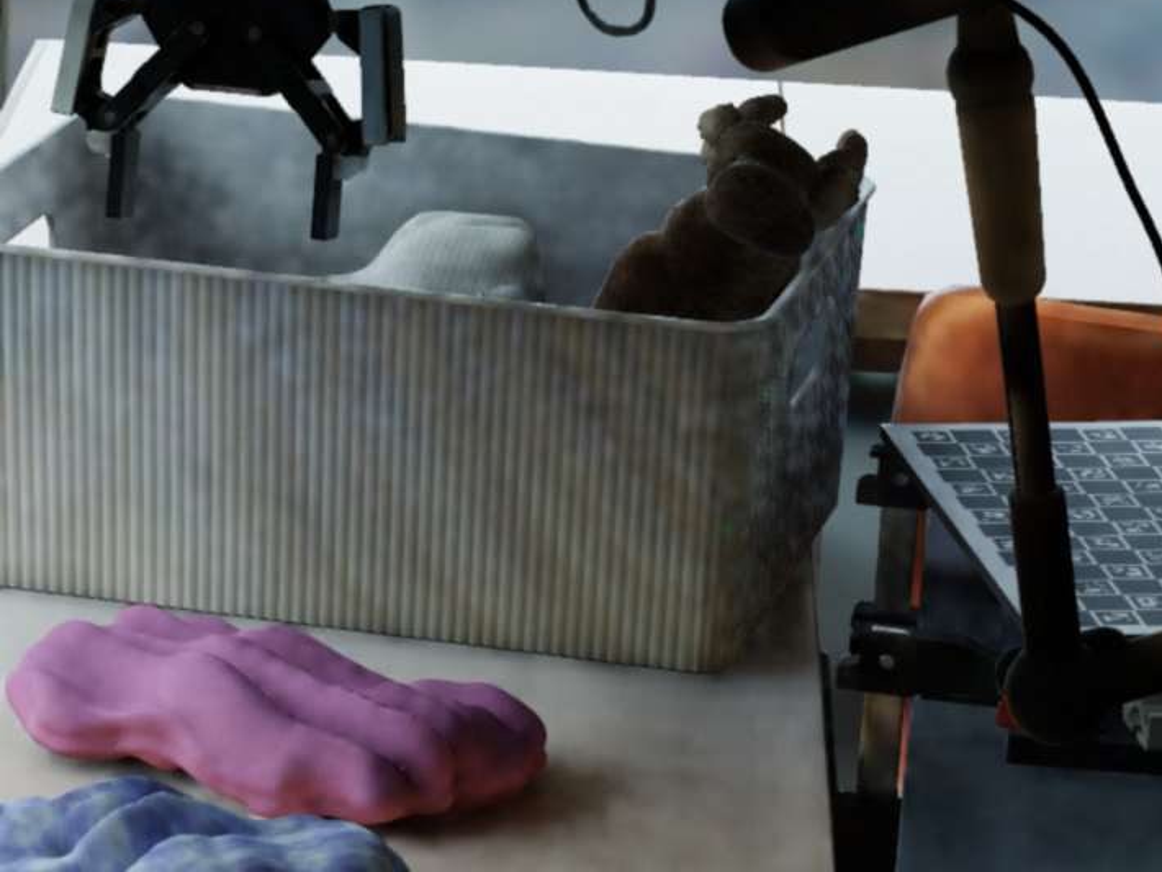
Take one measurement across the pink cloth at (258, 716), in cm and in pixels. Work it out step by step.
True span ≈ 21.5 cm
Endpoints: (26, 651), (520, 791)
Span in pixels = √((520 - 26)² + (791 - 651)²) = 513 px
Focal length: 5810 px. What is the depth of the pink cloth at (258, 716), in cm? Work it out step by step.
Distance = focal length × true span / span in pixels = 5810 × 21.5 / 513 = 243.5 cm
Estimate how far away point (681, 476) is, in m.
2.480
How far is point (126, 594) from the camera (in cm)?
254.5
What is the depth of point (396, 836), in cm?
229.4
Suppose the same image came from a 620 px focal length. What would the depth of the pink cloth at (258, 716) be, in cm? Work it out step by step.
Distance = focal length × true span / span in pixels = 620 × 21.5 / 513 = 26.0 cm
